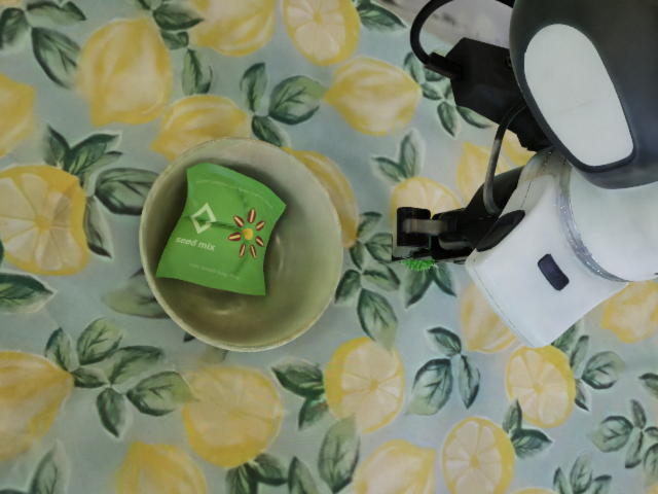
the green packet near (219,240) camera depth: 53cm.
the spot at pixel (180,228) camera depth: 52cm.
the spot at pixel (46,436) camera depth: 48cm.
